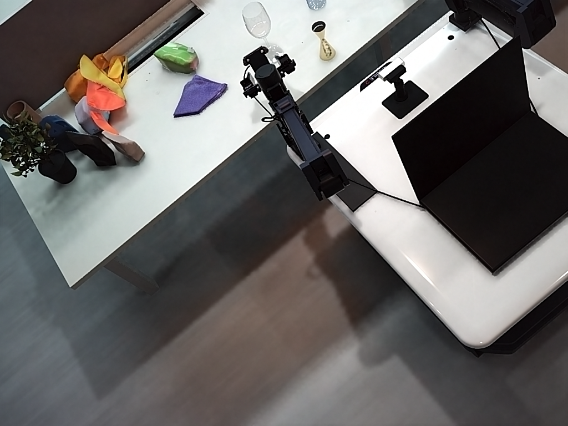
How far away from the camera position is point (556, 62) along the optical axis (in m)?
2.380

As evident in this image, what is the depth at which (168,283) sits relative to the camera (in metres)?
2.465

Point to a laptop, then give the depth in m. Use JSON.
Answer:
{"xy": [497, 204], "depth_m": 1.399}

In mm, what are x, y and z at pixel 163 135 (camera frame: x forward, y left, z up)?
(1834, 388, 249)

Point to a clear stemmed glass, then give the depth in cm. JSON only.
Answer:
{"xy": [262, 25], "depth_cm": 168.6}

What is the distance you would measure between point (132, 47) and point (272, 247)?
953mm

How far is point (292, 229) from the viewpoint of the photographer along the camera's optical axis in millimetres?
2404

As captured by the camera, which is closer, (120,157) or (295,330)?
(120,157)

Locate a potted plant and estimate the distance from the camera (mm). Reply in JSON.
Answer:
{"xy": [54, 164], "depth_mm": 1819}

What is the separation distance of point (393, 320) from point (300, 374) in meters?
0.402

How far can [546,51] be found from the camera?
7.926 ft

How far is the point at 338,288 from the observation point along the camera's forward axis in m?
2.236

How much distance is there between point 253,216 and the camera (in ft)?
8.152

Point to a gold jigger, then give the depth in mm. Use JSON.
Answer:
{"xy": [324, 50], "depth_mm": 1744}

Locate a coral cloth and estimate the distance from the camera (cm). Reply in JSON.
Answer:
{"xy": [92, 117], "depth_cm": 182.8}

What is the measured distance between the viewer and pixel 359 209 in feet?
5.003

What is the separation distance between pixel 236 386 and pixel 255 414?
5.24 inches

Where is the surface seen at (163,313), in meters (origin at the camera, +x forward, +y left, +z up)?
(2.411, 0.510, -0.424)

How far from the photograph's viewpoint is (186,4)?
6.782 feet

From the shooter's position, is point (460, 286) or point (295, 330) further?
point (295, 330)

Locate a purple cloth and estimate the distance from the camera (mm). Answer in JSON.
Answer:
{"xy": [191, 99], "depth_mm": 1846}

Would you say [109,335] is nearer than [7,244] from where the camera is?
Yes

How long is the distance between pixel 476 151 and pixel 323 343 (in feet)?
3.328
